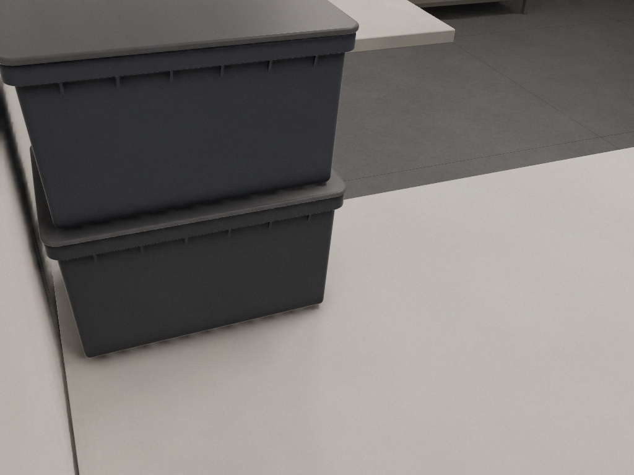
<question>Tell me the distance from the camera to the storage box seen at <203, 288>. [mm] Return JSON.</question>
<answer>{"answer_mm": 545}</answer>
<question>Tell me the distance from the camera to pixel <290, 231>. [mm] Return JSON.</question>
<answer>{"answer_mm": 544}</answer>
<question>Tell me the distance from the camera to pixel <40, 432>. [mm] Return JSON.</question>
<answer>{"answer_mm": 316}</answer>
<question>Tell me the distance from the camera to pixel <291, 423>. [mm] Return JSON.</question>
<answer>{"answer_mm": 506}</answer>
